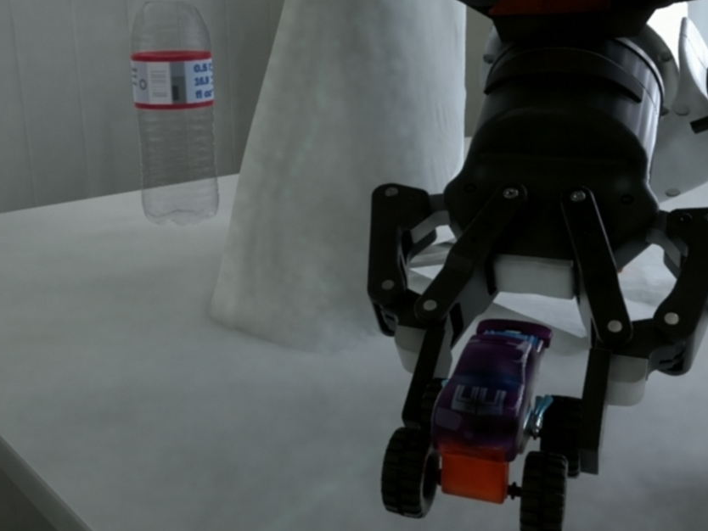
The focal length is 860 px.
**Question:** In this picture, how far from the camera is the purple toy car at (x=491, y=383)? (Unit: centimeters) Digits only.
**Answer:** 25.4

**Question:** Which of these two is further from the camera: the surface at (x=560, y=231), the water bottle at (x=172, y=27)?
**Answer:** water bottle at (x=172, y=27)

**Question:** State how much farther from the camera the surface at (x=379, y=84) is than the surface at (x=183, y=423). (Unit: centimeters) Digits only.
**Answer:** 10.7

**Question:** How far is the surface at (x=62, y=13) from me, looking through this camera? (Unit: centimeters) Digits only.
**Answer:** 120.3

